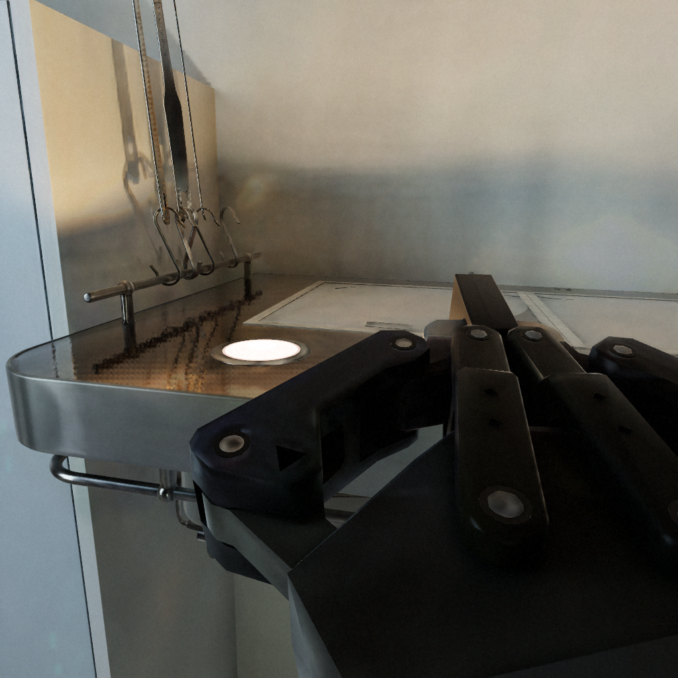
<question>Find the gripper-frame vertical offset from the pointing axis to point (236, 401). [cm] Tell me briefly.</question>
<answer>You'd move 9.0 cm down.</answer>
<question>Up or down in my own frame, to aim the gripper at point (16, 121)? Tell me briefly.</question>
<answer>Shift up.</answer>
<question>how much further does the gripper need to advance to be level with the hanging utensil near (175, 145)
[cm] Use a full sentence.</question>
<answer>The axial distance from the jaws to the hanging utensil near (175, 145) is 36.3 cm.</answer>
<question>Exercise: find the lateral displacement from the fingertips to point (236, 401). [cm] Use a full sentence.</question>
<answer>With respect to the gripper tips, the lateral displacement of point (236, 401) is 10.0 cm to the left.</answer>
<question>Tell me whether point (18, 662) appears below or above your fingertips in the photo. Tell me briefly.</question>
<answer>In the photo, point (18, 662) is below the fingertips.</answer>
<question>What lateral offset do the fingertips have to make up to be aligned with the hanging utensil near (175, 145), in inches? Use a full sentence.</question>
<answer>In the left-right direction, the hanging utensil near (175, 145) is displaced from the claw by 8.9 in to the left.</answer>
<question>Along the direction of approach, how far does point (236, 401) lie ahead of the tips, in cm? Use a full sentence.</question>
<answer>In the pointing direction, the distance still to close between the jaws and point (236, 401) is 6.1 cm.</answer>
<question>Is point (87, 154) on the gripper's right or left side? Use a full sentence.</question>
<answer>Aligning the TCP with point (87, 154) requires a shift to the left.</answer>
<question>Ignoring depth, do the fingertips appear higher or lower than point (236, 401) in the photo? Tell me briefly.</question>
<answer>The fingertips are higher in the photo.</answer>
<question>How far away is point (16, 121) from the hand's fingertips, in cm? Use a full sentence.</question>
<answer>Measured at the fingertips, my distance to point (16, 121) is 45.0 cm.</answer>
